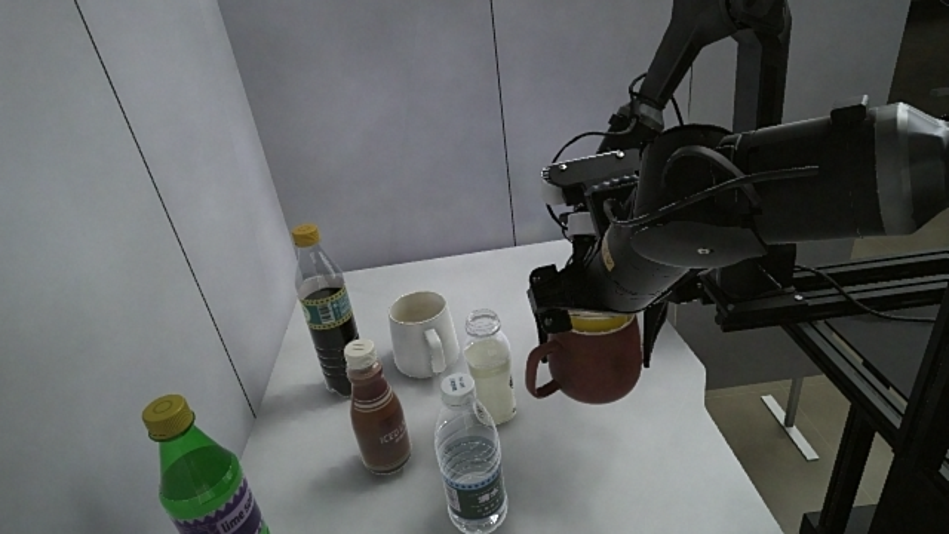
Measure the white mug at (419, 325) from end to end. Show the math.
Physical span ≈ 12.3 cm
Endpoints: (411, 292), (432, 376)
Span in the image = √((432 - 411)² + (376 - 292)²) = 87 px
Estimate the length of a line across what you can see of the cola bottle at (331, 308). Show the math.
Physical span ≈ 5.9 cm
Endpoints: (304, 317), (350, 302)
Span in the image = √((350 - 304)² + (317 - 302)²) = 48 px
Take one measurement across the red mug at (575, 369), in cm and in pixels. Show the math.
Physical span ≈ 11.3 cm
Endpoints: (525, 381), (641, 354)
Span in the image = √((641 - 525)² + (381 - 354)²) = 119 px
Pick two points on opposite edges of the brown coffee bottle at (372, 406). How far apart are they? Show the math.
Physical span ≈ 5.3 cm
Endpoints: (350, 413), (398, 399)
Span in the image = √((398 - 350)² + (413 - 399)²) = 50 px
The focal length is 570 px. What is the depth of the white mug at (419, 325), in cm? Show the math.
Depth = focal length × physical span / span in the image = 570 × 12.3 / 87 = 80.6 cm
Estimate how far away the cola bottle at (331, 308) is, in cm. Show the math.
Depth = focal length × physical span / span in the image = 570 × 5.9 / 48 = 70.1 cm
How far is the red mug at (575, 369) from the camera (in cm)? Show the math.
Depth = focal length × physical span / span in the image = 570 × 11.3 / 119 = 54.1 cm
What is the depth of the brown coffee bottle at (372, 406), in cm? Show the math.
Depth = focal length × physical span / span in the image = 570 × 5.3 / 50 = 60.4 cm
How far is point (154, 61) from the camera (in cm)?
63.5
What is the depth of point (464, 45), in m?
0.942
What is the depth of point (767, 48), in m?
0.648
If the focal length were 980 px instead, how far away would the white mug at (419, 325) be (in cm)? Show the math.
Depth = focal length × physical span / span in the image = 980 × 12.3 / 87 = 138.6 cm
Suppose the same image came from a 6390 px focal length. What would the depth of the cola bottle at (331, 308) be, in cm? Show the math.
Depth = focal length × physical span / span in the image = 6390 × 5.9 / 48 = 785.4 cm
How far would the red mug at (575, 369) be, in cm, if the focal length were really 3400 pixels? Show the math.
Depth = focal length × physical span / span in the image = 3400 × 11.3 / 119 = 322.9 cm
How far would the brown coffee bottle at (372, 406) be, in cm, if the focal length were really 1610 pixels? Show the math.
Depth = focal length × physical span / span in the image = 1610 × 5.3 / 50 = 170.7 cm
